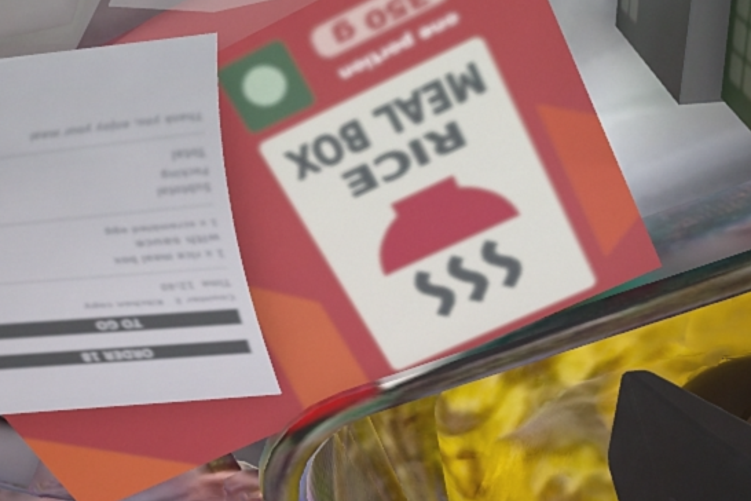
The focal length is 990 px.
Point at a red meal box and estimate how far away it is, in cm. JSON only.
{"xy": [328, 226], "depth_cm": 25.2}
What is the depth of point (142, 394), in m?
0.27
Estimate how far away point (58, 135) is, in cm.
23.4
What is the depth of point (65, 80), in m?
0.23
